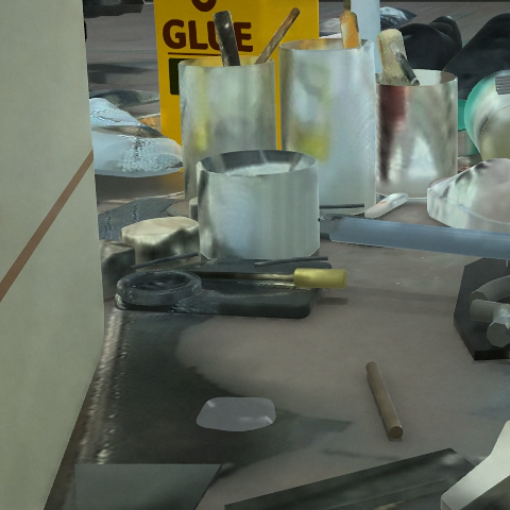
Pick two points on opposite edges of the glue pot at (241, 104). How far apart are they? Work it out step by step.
Physical size ≈ 7.6 cm
Endpoints: (179, 94), (276, 110)
Size in the image = √((276 - 179)² + (110 - 94)²) = 98 px
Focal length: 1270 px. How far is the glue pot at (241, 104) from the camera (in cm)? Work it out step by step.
Distance from the camera = focal length · physical size / size in the image = 1270 · 7.6 / 98 = 98.5 cm
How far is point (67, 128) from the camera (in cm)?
55.7
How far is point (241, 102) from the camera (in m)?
0.972
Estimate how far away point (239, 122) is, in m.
0.975
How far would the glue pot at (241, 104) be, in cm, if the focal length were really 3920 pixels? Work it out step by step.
Distance from the camera = focal length · physical size / size in the image = 3920 · 7.6 / 98 = 304.0 cm
